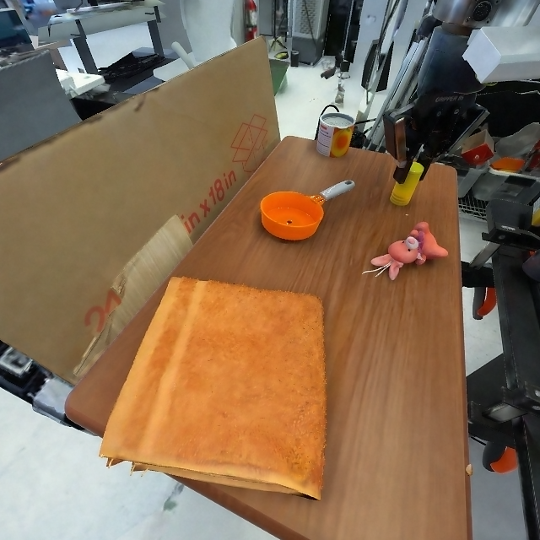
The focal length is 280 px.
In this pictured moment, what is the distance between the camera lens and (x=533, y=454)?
0.27 metres

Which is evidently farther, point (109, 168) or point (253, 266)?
point (253, 266)

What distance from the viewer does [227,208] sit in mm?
435

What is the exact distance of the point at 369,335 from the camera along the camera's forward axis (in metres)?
0.30

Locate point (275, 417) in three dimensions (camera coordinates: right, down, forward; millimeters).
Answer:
(4, 120, 225)

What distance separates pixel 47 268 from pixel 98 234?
0.06 metres

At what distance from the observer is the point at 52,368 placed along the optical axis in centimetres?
26.6

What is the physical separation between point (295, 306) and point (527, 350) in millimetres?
297

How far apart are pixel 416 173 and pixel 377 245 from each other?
0.401ft

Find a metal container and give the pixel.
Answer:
(343,118)

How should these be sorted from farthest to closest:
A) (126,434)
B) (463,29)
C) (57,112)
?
(57,112), (463,29), (126,434)

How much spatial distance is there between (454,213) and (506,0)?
255 mm

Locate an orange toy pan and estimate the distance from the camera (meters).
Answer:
[305,212], 0.427 meters

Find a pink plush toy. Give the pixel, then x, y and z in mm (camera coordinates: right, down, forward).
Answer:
[400, 250], at (163, -25, 345)

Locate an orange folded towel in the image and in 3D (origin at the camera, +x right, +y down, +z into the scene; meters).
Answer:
(195, 389), at (-0.063, 0.101, 0.235)

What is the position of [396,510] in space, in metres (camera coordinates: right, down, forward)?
(0.094, 0.179, 0.206)

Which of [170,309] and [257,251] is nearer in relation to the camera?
[170,309]

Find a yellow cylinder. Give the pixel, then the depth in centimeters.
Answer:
(415, 171), 39.6 centimeters

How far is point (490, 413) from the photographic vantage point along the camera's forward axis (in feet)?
1.01

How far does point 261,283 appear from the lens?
0.34 m

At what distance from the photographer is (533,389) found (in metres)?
0.26

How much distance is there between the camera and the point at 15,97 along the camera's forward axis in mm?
807
